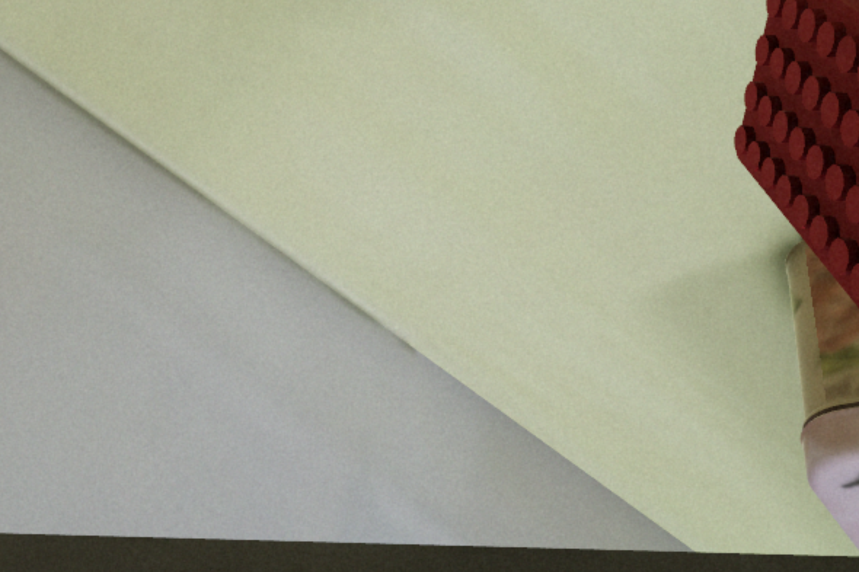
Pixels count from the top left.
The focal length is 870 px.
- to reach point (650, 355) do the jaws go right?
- yes
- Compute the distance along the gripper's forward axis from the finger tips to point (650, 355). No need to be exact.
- about 17cm
